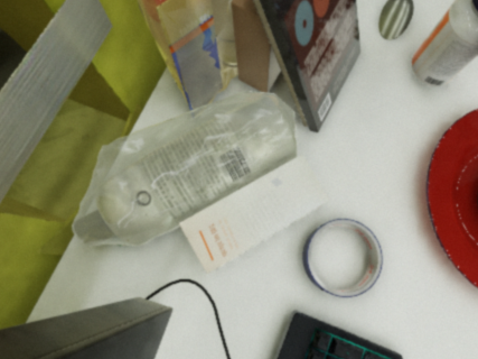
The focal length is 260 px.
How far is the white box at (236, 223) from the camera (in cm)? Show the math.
Real size ~ 13.9 cm
Opposite edges: (192, 248), (316, 179)
Apparent size = sqrt((316 - 192)**2 + (248 - 179)**2) = 142 px
Distance from the camera = focal length * real size / apparent size = 260 * 13.9 / 142 = 25.5 cm
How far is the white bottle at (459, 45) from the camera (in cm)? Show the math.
Real size ~ 6.0 cm
Opposite edges: (437, 23), (473, 59)
Apparent size = sqrt((473 - 437)**2 + (59 - 23)**2) = 51 px
Distance from the camera = focal length * real size / apparent size = 260 * 6.0 / 51 = 30.6 cm
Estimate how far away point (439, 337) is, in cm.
31.3
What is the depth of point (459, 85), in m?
0.37
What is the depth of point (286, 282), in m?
0.31
